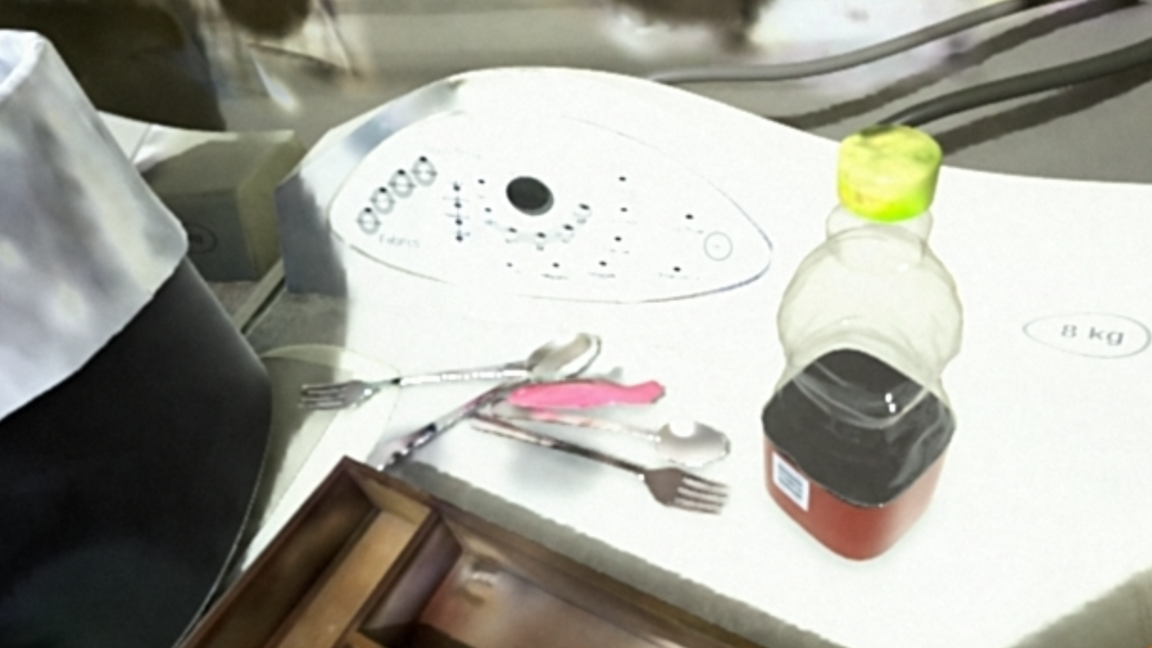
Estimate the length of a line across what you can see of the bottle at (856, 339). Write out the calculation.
Real span ≈ 7.7 cm
Edges: (776, 326), (957, 356)
Span in the image = √((957 - 776)² + (356 - 326)²) = 183 px
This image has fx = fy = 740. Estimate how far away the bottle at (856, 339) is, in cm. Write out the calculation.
Distance = focal length · real span / span in the image = 740 · 7.7 / 183 = 31.1 cm
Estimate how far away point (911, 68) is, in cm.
75.9
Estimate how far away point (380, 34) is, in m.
0.86
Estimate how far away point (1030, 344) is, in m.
0.46
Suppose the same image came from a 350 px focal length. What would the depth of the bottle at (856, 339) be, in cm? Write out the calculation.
Distance = focal length · real span / span in the image = 350 · 7.7 / 183 = 14.7 cm
